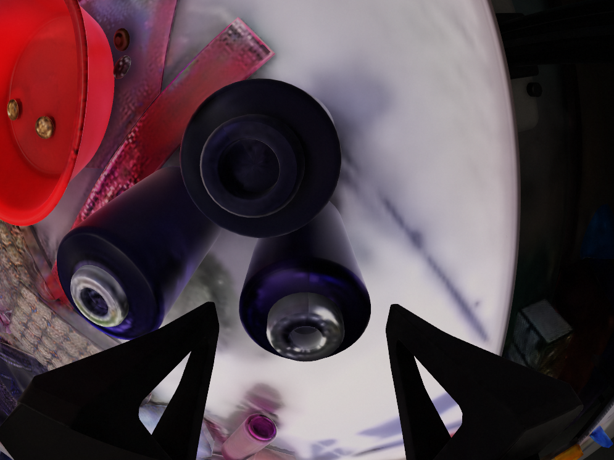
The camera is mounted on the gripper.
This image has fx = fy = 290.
Question: closer to camera: the pink cylinder at pixel (244, 447) or the dark blue cylinder at pixel (287, 275)?
[1] the dark blue cylinder
[2] the pink cylinder
Answer: [1]

Question: What's the camera depth reading for the dark thread spool at pixel (248, 186)?
[1] 0.4 inches
[2] 1.6 inches
[3] 3.0 inches
[4] 0.8 inches
Answer: [3]

Question: How far does the surface at (53, 185) lie from the point of view of this shot?
[1] 21.0 inches
[2] 8.9 inches
[3] 5.8 inches
[4] 13.7 inches
Answer: [3]

Question: Which one's nearer, the surface at (53, 31) or the surface at (283, 267)?
[1] the surface at (283, 267)
[2] the surface at (53, 31)
Answer: [1]

Question: The surface at (2, 246) and the surface at (93, 284): which is further from the camera?
[1] the surface at (2, 246)
[2] the surface at (93, 284)
Answer: [1]

Question: Please tell me the depth of the surface at (407, 418) as seen from the camera.
[1] 6.7 inches
[2] 3.2 inches
[3] 14.1 inches
[4] 29.6 inches
Answer: [2]

Question: How far from the surface at (2, 246) is the pink cylinder at pixel (244, 447)?
[1] 7.6 inches
[2] 12.4 inches
[3] 20.1 inches
Answer: [2]

